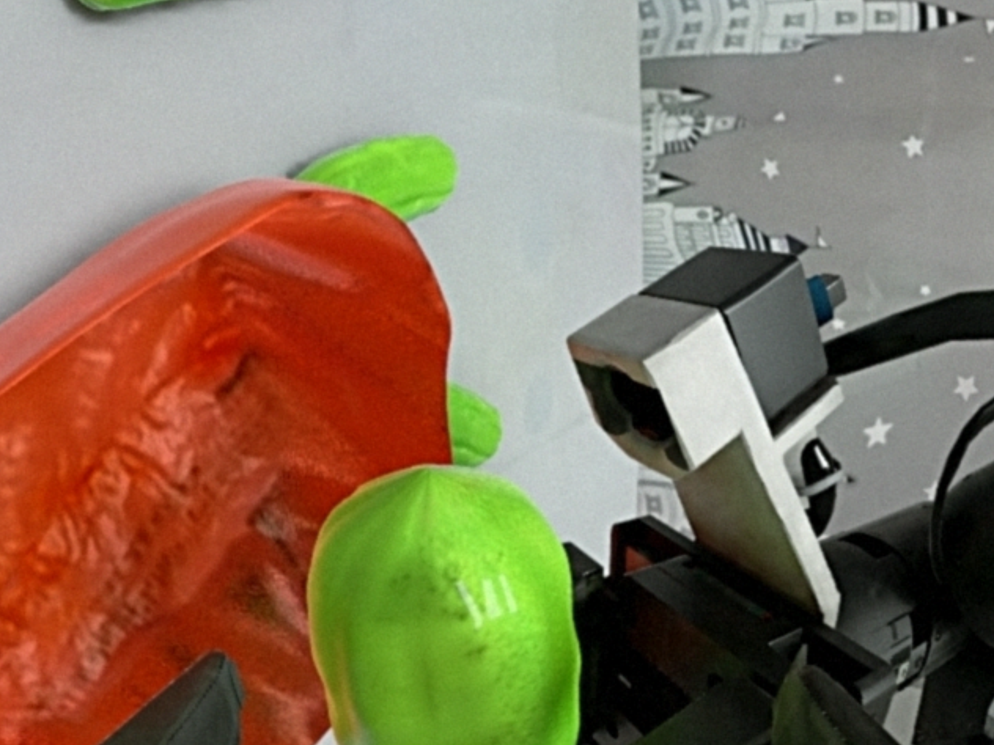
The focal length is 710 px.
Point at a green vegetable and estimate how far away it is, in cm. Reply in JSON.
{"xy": [423, 571], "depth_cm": 10.1}
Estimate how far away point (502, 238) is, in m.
0.472
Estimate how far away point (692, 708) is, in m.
0.134
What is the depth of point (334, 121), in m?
0.328
